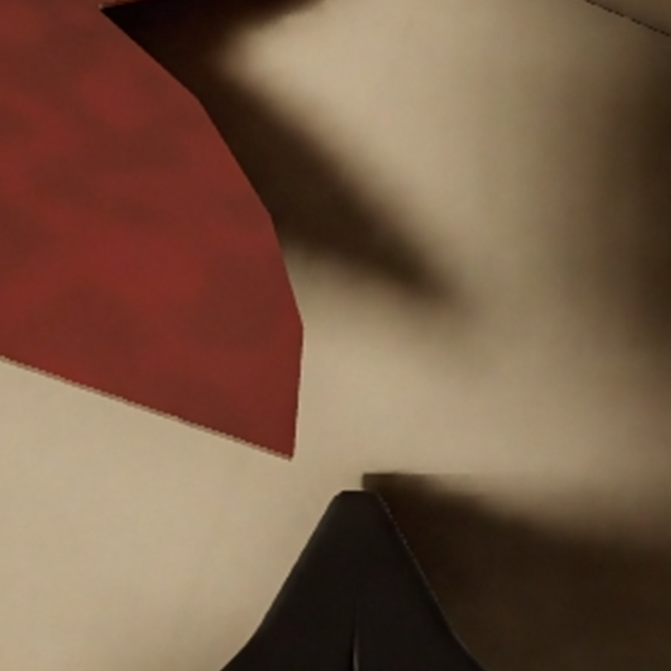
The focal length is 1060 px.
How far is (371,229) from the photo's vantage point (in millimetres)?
115

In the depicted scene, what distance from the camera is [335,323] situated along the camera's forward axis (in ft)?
0.384

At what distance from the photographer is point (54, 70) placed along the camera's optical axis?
0.077 metres

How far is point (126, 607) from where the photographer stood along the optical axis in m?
0.121

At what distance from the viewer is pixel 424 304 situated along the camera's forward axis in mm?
117

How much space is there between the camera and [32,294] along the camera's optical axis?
64 millimetres

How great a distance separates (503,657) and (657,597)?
0.064 feet

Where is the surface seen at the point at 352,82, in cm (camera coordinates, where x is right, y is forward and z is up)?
(0.2, 11.2, 2.7)

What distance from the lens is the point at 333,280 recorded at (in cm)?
11.6

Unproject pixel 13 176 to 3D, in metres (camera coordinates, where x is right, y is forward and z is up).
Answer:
(-0.021, 0.069, 0.011)

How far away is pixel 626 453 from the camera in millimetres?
123

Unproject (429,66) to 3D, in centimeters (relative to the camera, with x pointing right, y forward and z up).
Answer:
(1.0, 11.2, 2.9)

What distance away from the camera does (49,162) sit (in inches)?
2.80
